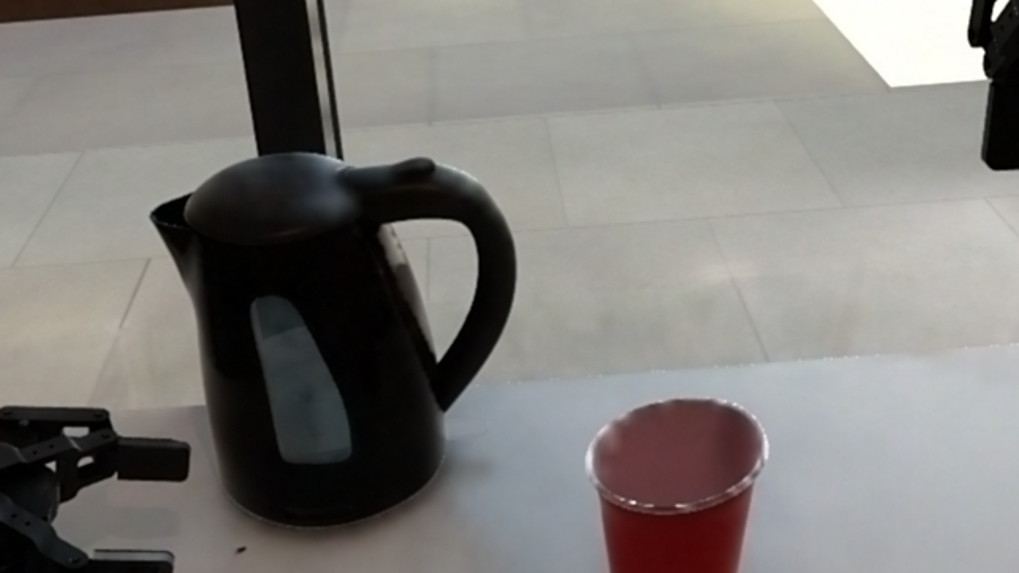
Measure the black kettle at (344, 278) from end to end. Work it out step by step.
Actual size: about 22.9 cm
Endpoints: (311, 153), (404, 501)
Apparent size = sqrt((404 - 311)^2 + (501 - 153)^2) = 360 px
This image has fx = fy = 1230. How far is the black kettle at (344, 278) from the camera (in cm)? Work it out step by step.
Distance from the camera = focal length * actual size / apparent size = 1230 * 22.9 / 360 = 78.2 cm
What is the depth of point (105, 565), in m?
0.581
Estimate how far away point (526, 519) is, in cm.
77.9
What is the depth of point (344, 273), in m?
0.734
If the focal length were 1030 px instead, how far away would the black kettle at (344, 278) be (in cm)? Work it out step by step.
Distance from the camera = focal length * actual size / apparent size = 1030 * 22.9 / 360 = 65.5 cm
